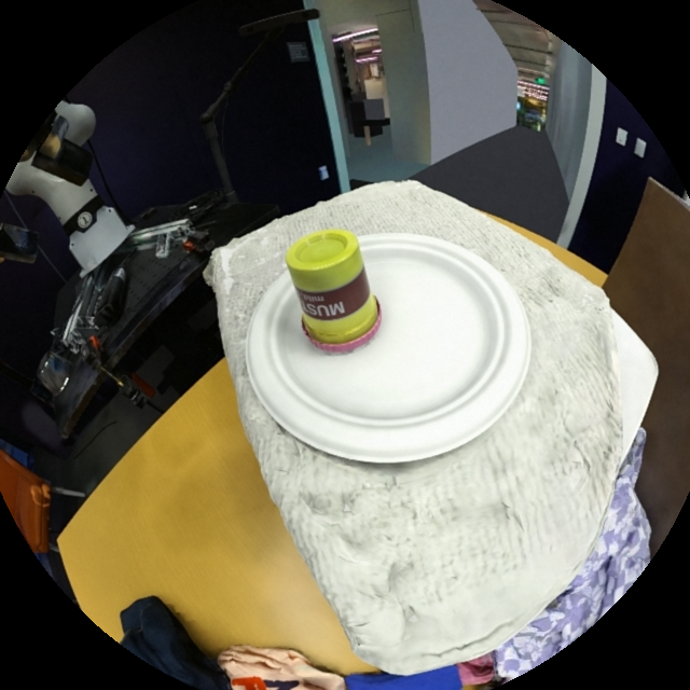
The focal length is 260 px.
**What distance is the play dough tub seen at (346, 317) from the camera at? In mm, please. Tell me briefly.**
Close to 134 mm.

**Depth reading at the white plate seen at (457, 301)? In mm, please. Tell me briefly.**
Approximately 159 mm.

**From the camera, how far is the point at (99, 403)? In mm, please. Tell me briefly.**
Around 1202 mm.

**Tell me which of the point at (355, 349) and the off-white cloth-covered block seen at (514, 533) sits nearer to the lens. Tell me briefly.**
the off-white cloth-covered block seen at (514, 533)

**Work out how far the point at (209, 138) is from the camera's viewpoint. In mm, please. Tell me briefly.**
398 mm or so.

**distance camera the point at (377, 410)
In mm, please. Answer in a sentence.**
It's roughly 124 mm from the lens.

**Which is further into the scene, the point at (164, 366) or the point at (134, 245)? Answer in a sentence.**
The point at (164, 366) lies farther out.

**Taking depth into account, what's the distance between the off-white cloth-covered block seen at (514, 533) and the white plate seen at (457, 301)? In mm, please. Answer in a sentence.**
I get 139 mm.

